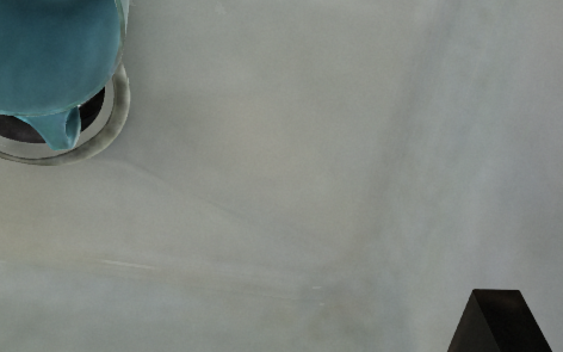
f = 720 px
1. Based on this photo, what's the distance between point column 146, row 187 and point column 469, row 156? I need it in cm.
Roughly 17.3 centimeters.
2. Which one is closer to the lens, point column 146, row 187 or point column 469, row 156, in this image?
Point column 469, row 156.
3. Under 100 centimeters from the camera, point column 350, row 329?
Yes.
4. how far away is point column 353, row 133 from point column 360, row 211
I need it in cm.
Roughly 5.4 centimeters.
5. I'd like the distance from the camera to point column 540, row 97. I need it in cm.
Roughly 26.1 centimeters.
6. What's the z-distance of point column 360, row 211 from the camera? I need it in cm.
Roughly 39.9 centimeters.
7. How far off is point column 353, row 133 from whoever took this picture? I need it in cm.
Roughly 36.3 centimeters.
